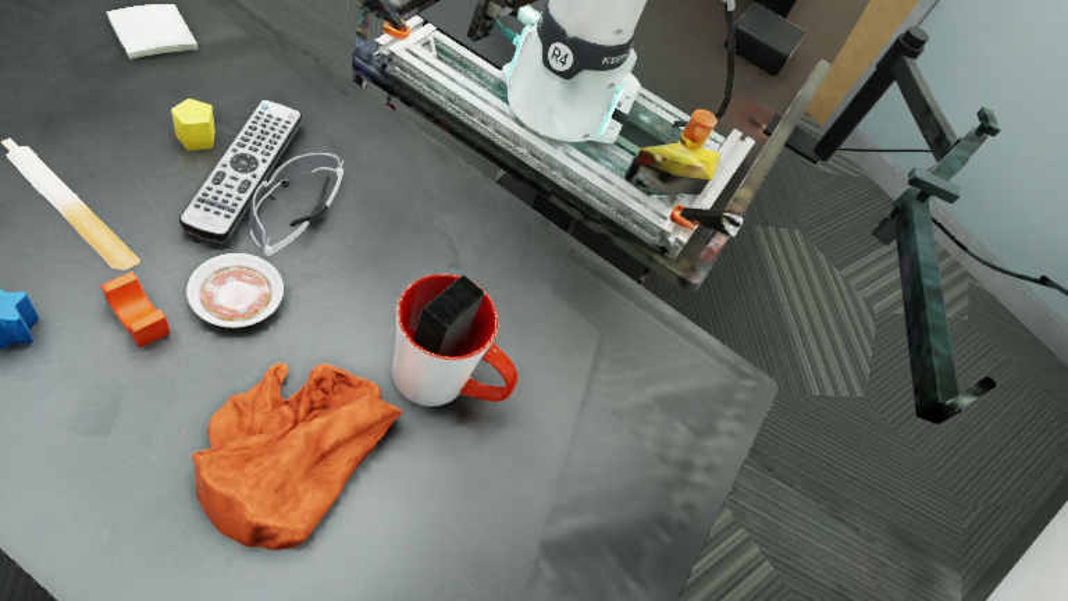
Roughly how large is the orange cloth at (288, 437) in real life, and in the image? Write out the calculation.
Real size ≈ 16.9 cm
Edge pixels: (218, 531), (341, 368)
Size in the image = √((341 − 218)² + (531 − 368)²) = 204 px
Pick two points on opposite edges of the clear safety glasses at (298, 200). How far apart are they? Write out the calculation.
Real size ≈ 6.9 cm
Edge pixels: (273, 172), (314, 219)
Size in the image = √((314 − 273)² + (219 − 172)²) = 62 px
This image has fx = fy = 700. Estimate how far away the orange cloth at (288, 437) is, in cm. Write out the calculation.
Distance = focal length × real size ÷ size in the image = 700 × 16.9 ÷ 204 = 58.0 cm
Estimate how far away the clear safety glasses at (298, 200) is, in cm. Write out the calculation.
Distance = focal length × real size ÷ size in the image = 700 × 6.9 ÷ 62 = 77.9 cm
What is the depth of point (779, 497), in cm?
171.7
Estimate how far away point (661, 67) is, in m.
1.175
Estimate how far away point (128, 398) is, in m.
0.610
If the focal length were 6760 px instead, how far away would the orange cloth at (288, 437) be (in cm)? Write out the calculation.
Distance = focal length × real size ÷ size in the image = 6760 × 16.9 ÷ 204 = 560.0 cm
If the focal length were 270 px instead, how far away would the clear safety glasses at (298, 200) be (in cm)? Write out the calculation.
Distance = focal length × real size ÷ size in the image = 270 × 6.9 ÷ 62 = 30.0 cm
